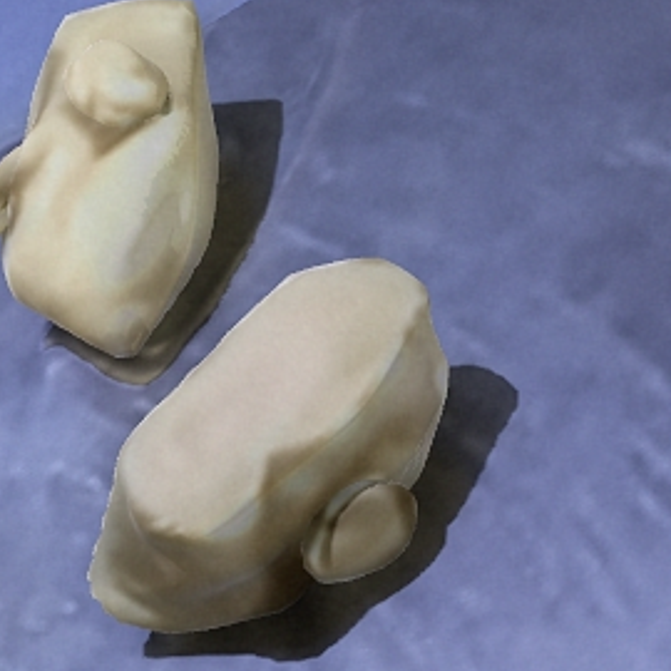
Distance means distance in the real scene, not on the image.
1. how far apart the point at <657, 284> and the point at <150, 639>
15.3cm
2. Tell me how far into the scene the point at <647, 185> sits, measured from the camera.
77.1cm
3. Estimate the camera's range to the point at <219, 555>.
68.1cm
4. Taking depth into account, what's the distance between the point at <219, 555> and the point at <647, 185>?
16.6cm
5. How much farther away does the point at <113, 13> sit than the point at <398, 393>?
15.2cm
